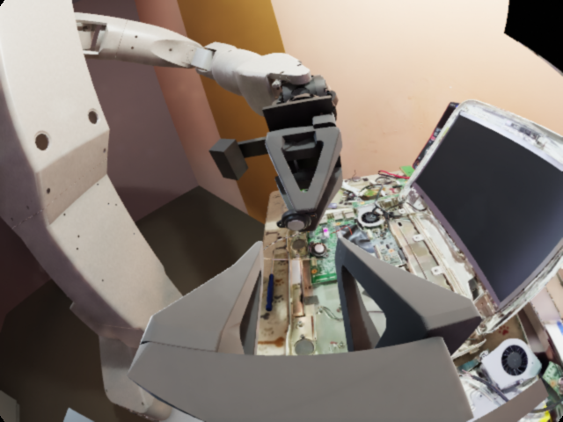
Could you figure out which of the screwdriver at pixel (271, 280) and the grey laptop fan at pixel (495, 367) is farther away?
the screwdriver
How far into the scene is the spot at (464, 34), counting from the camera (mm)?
308 mm
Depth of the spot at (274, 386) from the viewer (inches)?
1.4 in
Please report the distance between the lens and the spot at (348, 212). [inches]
14.9 in
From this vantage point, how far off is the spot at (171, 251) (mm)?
1744 mm
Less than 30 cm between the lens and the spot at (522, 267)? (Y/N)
Y
